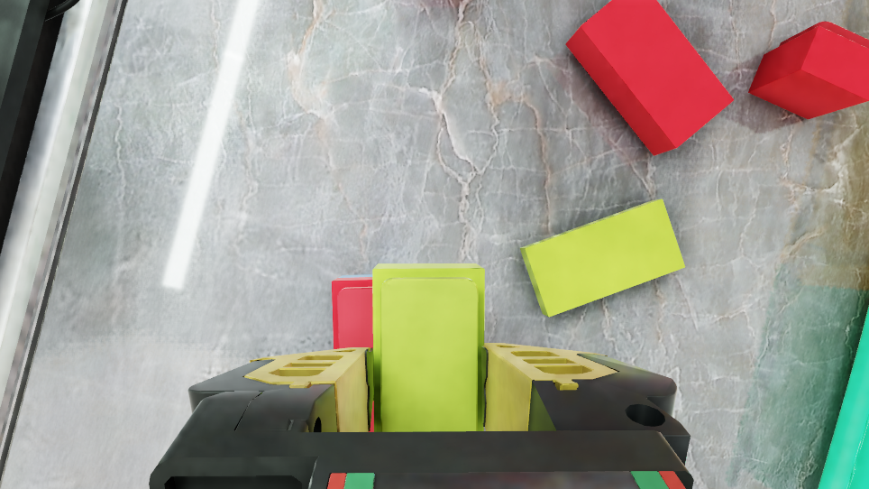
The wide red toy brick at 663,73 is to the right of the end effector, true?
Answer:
yes
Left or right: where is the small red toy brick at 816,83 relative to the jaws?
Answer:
right
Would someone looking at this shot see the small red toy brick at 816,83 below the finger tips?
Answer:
no
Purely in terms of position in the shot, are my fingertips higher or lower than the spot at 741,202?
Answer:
lower
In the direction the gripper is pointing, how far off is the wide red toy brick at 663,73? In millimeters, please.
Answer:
84
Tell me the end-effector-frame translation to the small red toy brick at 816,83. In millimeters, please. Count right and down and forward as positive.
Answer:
160, -76, 82
